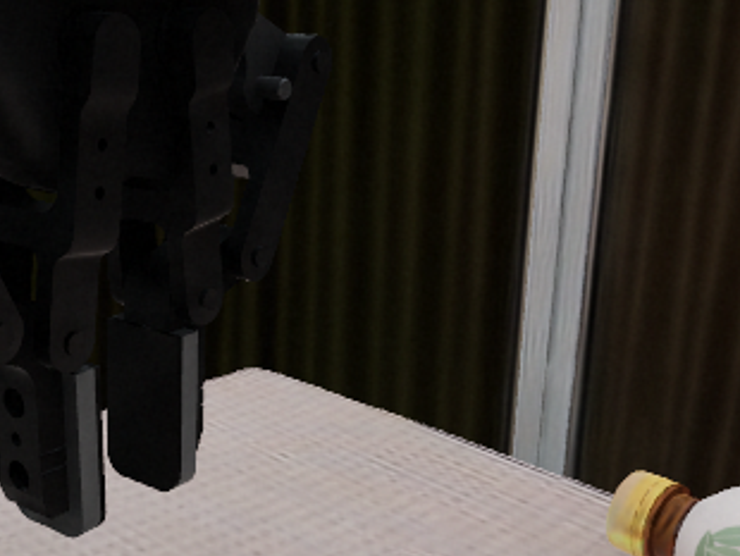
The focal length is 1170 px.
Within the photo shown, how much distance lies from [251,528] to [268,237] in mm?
306

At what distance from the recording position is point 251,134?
0.27 meters

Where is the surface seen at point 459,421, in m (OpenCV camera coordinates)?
(0.069, 0.113, 0.941)

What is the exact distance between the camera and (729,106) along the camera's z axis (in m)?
0.79

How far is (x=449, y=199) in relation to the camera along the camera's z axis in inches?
35.47

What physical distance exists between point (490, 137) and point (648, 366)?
0.651ft

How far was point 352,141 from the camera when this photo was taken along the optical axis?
0.92 meters

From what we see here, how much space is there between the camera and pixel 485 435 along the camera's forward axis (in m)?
0.94

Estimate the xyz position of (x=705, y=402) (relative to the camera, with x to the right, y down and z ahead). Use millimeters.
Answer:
(226, 85, 834)

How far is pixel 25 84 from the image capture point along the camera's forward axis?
203mm

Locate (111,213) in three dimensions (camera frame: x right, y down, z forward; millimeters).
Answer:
(-49, -12, 219)

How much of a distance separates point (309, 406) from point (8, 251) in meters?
0.47

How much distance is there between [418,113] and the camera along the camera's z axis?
89.5cm

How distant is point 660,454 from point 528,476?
27.4cm

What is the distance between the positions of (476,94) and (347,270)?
17.8 centimetres

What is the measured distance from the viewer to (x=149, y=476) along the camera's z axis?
26.4cm

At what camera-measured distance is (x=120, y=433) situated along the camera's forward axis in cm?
26.7
